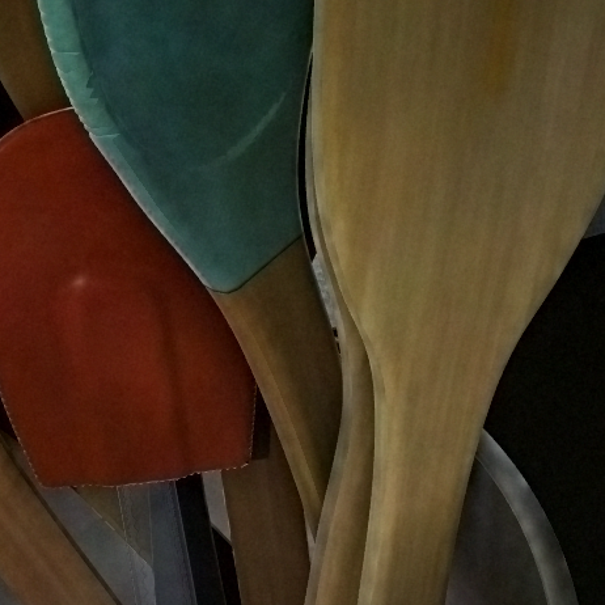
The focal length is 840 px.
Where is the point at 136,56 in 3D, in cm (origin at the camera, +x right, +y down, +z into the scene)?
(-2.4, -3.6, 12.4)

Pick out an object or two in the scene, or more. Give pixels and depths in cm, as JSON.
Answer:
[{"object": "flat wooden spatula", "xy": [443, 256], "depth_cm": 14.0}]

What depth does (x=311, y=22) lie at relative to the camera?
0.469ft

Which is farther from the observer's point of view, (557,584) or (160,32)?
(557,584)

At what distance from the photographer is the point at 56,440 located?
6.72 inches

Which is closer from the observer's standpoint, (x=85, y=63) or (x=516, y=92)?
(x=85, y=63)

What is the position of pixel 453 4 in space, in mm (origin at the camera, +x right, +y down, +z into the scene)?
(21, -41, 123)

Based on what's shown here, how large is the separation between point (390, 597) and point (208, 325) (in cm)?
6.9

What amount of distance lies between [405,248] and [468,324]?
0.02 m

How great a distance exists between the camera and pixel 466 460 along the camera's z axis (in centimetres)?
16.6

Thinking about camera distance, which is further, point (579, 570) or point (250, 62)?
point (579, 570)

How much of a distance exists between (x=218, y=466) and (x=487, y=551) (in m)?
0.06

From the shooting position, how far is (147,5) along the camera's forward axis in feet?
0.40

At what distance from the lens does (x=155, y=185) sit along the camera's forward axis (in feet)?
0.42

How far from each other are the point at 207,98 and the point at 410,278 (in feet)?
0.14

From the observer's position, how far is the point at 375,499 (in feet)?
0.54

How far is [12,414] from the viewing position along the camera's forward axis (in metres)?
0.17

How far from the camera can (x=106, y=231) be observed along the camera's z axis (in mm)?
154
